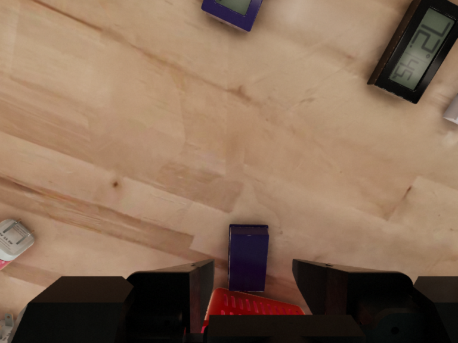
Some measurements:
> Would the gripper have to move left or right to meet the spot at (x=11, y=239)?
left
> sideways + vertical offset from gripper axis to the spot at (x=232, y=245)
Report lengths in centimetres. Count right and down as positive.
[-1.5, -0.4]
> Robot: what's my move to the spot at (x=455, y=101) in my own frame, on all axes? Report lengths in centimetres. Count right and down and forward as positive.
[14.1, -11.4, 0.9]
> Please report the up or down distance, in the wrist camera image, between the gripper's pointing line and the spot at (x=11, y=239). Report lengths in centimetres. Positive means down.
-1.0
